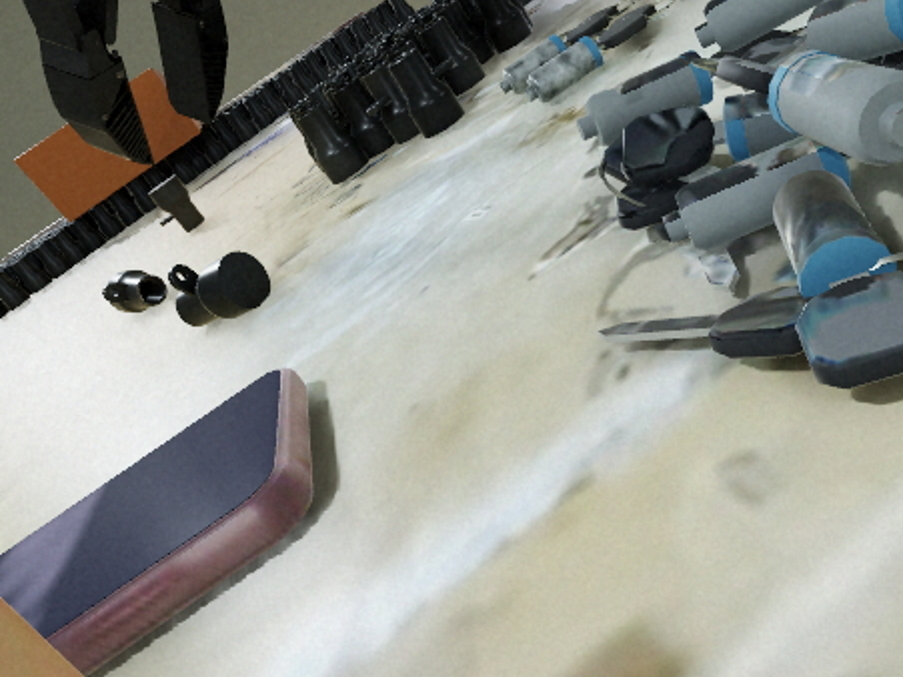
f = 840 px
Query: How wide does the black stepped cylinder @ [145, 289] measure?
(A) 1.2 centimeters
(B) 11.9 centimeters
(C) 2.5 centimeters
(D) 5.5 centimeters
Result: C
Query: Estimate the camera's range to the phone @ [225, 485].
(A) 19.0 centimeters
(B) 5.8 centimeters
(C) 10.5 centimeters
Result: A
